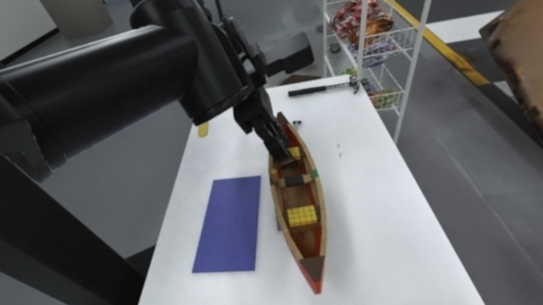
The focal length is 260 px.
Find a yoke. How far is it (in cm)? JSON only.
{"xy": [289, 183], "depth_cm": 50.0}
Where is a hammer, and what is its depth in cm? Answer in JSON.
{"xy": [305, 91], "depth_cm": 91.0}
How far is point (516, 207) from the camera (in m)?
1.299
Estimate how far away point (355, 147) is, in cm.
69.8
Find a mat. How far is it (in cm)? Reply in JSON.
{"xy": [239, 242], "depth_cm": 56.0}
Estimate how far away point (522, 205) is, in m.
1.304
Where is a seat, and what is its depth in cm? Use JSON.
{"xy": [311, 215], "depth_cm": 44.2}
